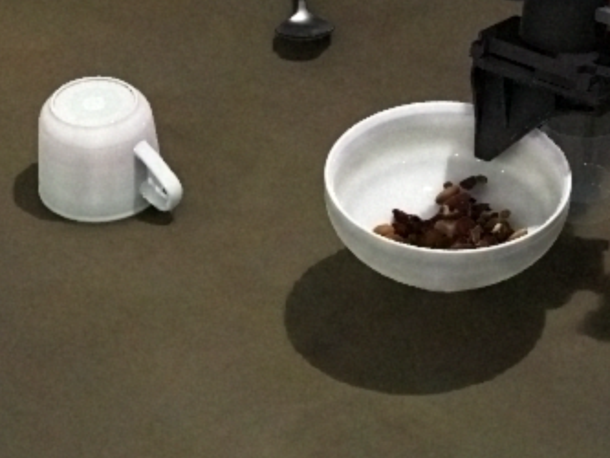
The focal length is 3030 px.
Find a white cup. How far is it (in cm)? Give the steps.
Location: (85, 184)
Opposite edges: (109, 77), (109, 221)
Size in the image = 221 − 77 = 144 px
True size ≈ 10.4 cm
Depth = focal length × true size / size in the image = 3030 × 10.4 / 144 = 218.8 cm
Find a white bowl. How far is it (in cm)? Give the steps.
Location: (376, 149)
Opposite edges: (324, 196), (569, 196)
Size in the image = 569 − 324 = 245 px
True size ≈ 16.5 cm
Depth = focal length × true size / size in the image = 3030 × 16.5 / 245 = 204.1 cm
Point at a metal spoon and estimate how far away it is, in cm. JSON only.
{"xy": [301, 26], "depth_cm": 233.3}
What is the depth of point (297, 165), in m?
2.19
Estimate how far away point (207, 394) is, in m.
1.98
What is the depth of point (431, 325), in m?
2.03
